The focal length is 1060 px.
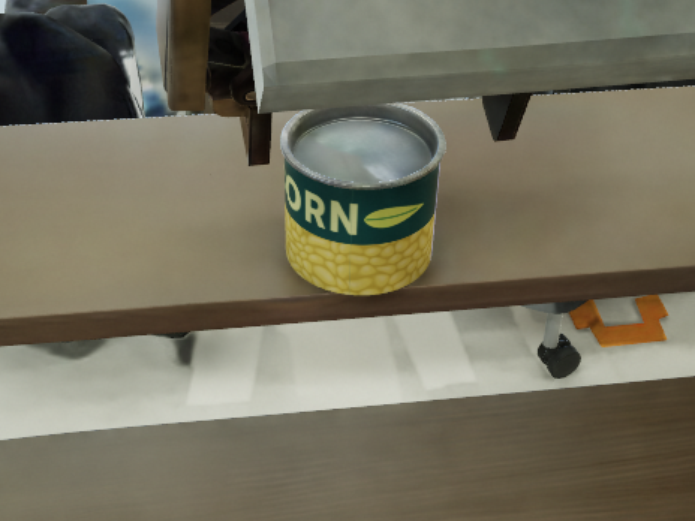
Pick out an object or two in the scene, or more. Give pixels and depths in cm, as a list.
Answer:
- corn can (381,196): 40.5 cm

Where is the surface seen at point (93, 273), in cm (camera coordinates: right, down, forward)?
(-10.7, 0.5, 44.4)

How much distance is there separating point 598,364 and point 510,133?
1.270 meters

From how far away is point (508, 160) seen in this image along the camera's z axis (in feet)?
1.695

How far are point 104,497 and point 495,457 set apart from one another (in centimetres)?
19.6

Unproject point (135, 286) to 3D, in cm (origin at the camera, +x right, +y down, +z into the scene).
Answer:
(-8.8, 1.1, 43.7)

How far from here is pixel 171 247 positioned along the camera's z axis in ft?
1.503

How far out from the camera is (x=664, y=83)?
126.5 centimetres

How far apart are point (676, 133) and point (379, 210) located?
20.7 cm

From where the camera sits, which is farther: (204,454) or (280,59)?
(204,454)

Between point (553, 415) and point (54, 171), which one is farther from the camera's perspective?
point (553, 415)

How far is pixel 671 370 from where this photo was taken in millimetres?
1589

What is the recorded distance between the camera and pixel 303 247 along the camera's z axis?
0.432m

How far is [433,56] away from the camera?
188mm

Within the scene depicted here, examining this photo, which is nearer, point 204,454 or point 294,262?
point 294,262

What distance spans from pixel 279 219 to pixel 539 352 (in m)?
1.148

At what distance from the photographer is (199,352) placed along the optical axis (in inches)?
62.34

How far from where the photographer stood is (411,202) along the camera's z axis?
0.413 m
